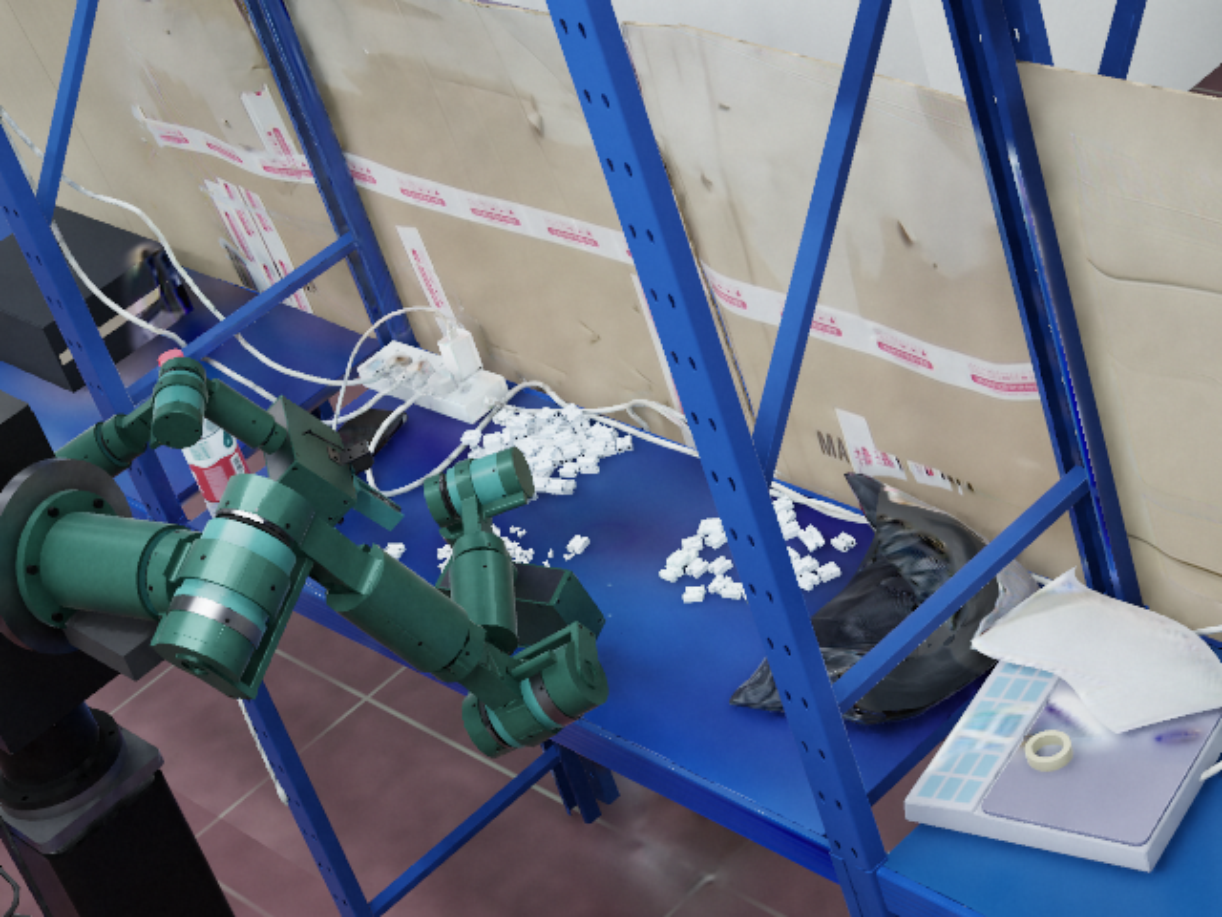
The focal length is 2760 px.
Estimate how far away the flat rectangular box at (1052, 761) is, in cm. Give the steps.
Actual size ≈ 24.6 cm
Edge pixels: (947, 739), (1197, 792)
Size in the image = √((1197 - 947)² + (792 - 739)²) = 256 px
Distance = focal length × actual size / size in the image = 2760 × 24.6 / 256 = 265.2 cm
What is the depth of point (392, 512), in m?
3.135
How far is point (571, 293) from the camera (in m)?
3.206
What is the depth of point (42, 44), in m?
3.762
